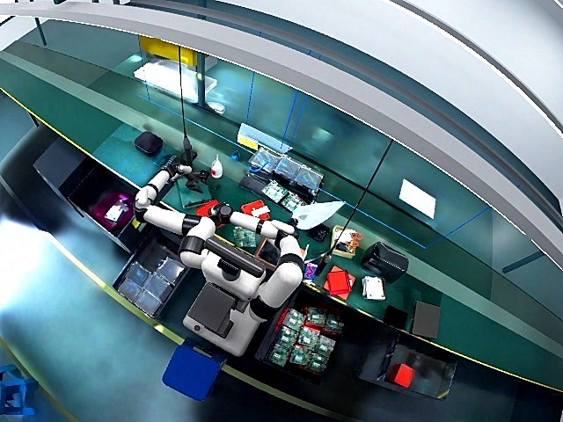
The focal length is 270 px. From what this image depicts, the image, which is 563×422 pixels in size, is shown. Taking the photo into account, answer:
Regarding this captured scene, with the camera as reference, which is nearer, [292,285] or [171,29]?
[171,29]

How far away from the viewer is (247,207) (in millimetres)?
1502

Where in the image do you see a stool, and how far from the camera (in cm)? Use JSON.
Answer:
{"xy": [187, 377], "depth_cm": 126.6}

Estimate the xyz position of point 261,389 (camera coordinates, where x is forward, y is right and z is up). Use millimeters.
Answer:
(1675, -146, -1321)

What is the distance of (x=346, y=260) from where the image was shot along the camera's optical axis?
1.481 meters

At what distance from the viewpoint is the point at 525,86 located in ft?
3.119

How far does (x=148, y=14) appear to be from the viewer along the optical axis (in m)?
0.514

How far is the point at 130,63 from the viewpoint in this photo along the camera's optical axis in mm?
2000

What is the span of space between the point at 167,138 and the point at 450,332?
7.455ft

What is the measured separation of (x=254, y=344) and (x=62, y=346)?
5.248ft

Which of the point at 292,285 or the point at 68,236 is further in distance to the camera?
the point at 68,236

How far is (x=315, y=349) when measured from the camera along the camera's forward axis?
1507 mm

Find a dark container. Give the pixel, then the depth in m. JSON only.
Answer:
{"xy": [144, 140], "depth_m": 1.545}

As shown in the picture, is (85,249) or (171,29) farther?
(85,249)

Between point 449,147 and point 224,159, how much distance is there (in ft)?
4.573

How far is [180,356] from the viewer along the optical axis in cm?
131.6

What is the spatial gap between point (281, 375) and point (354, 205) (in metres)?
1.356

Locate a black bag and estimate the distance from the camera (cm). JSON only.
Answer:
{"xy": [388, 270], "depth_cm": 136.2}

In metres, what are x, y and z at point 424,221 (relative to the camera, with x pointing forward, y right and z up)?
(1.765, 1.040, -0.080)

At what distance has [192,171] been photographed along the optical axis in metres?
1.267
